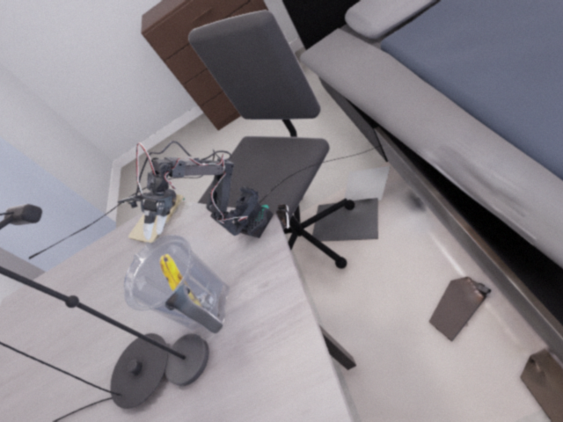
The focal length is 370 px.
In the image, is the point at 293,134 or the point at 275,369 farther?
the point at 293,134

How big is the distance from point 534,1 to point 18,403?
2380 millimetres

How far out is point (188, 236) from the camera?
116.3cm

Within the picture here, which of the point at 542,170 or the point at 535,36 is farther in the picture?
the point at 535,36

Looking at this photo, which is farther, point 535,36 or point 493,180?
point 535,36

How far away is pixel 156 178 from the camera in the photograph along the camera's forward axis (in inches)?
32.36

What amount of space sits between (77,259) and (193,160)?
83.7 centimetres

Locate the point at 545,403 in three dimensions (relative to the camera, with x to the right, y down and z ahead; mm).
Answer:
(769, 562, 1097)

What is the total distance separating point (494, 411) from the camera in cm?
115.7

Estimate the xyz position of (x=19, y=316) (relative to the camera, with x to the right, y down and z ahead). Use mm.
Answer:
(-954, 383, 1356)

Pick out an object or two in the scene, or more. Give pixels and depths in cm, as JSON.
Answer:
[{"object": "dark brown slab", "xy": [554, 387], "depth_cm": 111.0}, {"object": "yellow banana", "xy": [174, 276], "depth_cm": 89.6}, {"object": "clear blender jar", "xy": [142, 291], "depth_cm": 86.0}]

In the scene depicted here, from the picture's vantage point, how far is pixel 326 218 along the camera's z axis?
1933mm

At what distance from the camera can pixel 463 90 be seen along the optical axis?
1487mm

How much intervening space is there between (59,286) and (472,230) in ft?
4.825

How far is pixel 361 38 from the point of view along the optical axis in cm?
217.4

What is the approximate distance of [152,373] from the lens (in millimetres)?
881

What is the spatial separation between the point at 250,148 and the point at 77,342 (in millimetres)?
1016

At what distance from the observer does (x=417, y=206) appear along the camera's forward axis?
172.7 cm
